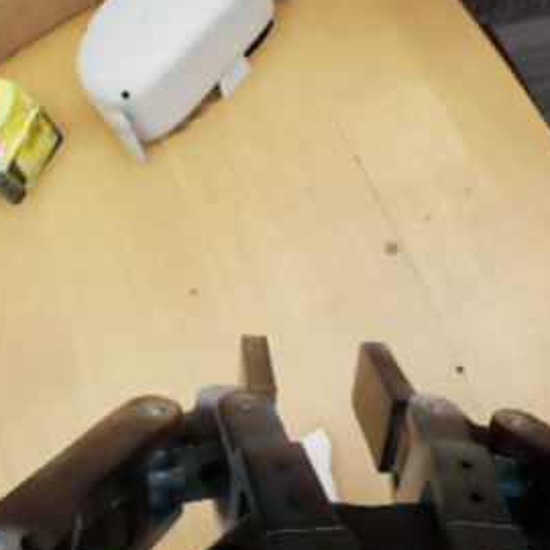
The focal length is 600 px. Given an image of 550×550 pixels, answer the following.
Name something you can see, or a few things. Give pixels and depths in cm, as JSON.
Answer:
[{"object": "headset", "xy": [163, 5], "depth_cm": 37.8}]

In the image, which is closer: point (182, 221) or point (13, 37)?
point (182, 221)

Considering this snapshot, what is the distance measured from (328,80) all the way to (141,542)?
389 mm

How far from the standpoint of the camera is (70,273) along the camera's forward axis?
0.414 meters

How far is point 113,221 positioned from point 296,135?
0.475 feet

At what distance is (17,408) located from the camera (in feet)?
1.274

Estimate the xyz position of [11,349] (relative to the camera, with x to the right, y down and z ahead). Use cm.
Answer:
(-19.0, 5.1, 40.2)

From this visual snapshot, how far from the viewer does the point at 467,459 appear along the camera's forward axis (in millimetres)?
102

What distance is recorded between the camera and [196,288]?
1.306 ft

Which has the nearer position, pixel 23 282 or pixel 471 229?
pixel 471 229

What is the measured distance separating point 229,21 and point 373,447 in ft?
1.092

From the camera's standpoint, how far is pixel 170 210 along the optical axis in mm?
418

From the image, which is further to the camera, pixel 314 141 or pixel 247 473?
pixel 314 141

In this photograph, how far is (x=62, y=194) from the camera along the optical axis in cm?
43.5

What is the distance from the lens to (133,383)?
38.3 cm

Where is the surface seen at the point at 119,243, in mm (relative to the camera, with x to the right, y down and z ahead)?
(-110, -23, 416)

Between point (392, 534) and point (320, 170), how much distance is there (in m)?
0.343

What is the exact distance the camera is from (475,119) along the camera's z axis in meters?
0.412
